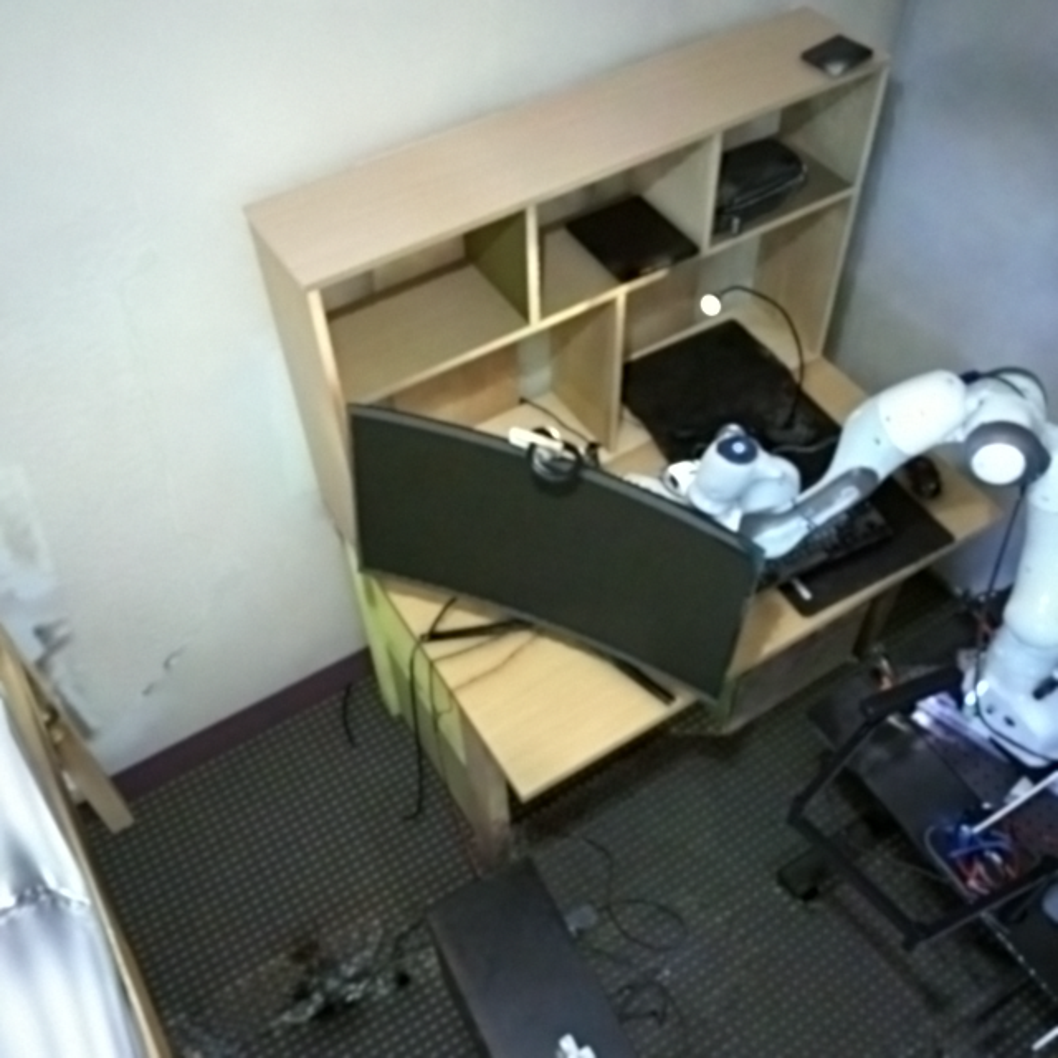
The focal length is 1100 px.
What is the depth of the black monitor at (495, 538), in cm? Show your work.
Physical size ≈ 72.2 cm
Edges: (352, 502), (750, 603)
Apparent size = √((750 - 352)² + (603 - 502)²) = 411 px
Depth = focal length · physical size / apparent size = 1100 · 72.2 / 411 = 193.2 cm
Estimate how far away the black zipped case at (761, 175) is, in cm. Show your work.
Physical size ≈ 16.5 cm
Edges: (756, 219), (766, 137)
Apparent size = √((766 - 756)² + (219 - 137)²) = 83 px
Depth = focal length · physical size / apparent size = 1100 · 16.5 / 83 = 218.7 cm
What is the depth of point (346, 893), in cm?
265.7
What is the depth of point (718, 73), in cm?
205.2
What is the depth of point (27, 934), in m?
1.481
